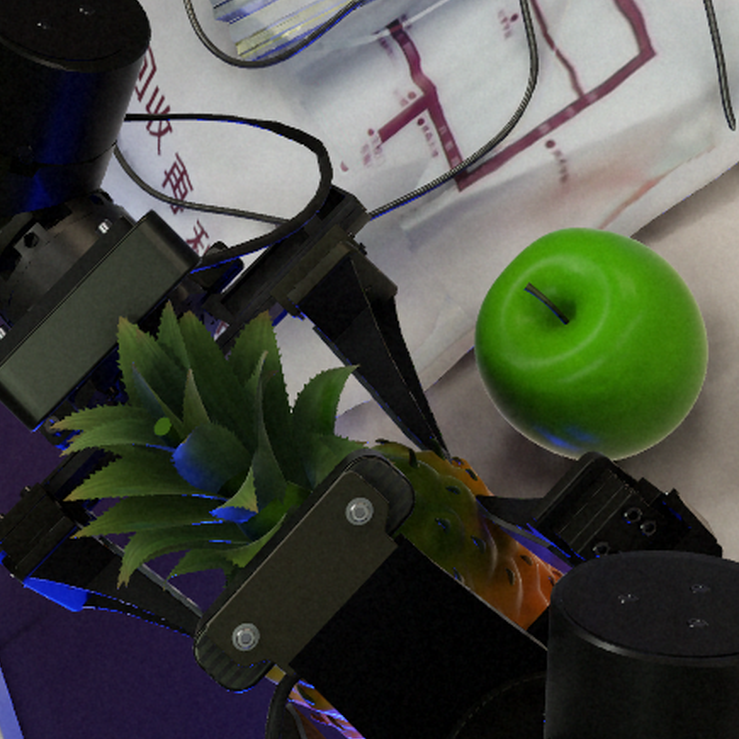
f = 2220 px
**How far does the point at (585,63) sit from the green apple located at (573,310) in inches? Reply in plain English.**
The distance is about 5.2 inches.

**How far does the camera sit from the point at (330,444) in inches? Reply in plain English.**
I'd say 26.2 inches.

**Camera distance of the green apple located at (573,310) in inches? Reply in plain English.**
Close to 30.1 inches.

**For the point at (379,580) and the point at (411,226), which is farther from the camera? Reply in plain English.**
The point at (411,226) is farther.

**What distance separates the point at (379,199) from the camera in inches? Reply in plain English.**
35.0 inches.

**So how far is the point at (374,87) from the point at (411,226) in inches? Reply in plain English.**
They're about 2.7 inches apart.

